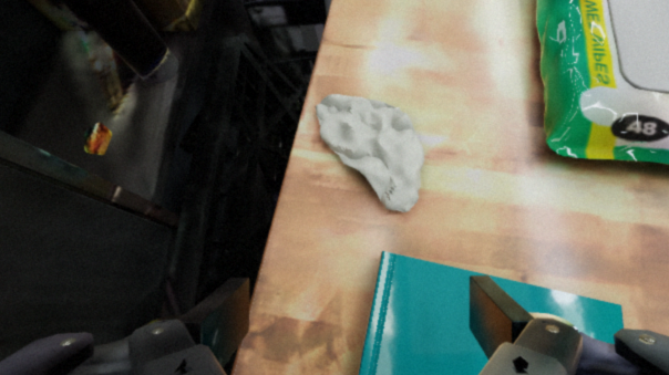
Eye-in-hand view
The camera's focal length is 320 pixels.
1. Does the TCP fall short of the crumpled white tissue after 200 millimetres along its heading? Write 1 for yes and 0 for no.
0
2. which direction should the robot hand go, and how much, to face the crumpled white tissue straight on
Use a full sentence.
The sideways and vertical offset from the gripper's axis to the crumpled white tissue is 15 millimetres right and 65 millimetres up.
3. Sideways move to line up with the spot at pixel (x=652, y=94), please. Use a full sentence.
The sideways correction needed to align the end effector with the spot at pixel (x=652, y=94) is 233 millimetres right.
4. How far is the spot at pixel (x=444, y=349) from the end effector fingertips? Reply in plain English.
Straight-line range from the fingertips to the spot at pixel (x=444, y=349): 98 millimetres.
5. How far left or right should I steer the arm to line up with the spot at pixel (x=288, y=220)? Use a full sentence.
The arm's lateral step to align the jaws with the spot at pixel (x=288, y=220) is 58 millimetres left.
6. Please tell me if, in the camera image, the end effector must shift up or down to be aimed at the spot at pixel (x=652, y=94). Use a full sentence.
To be aimed dead at the spot at pixel (x=652, y=94), I should move in my camera view up.
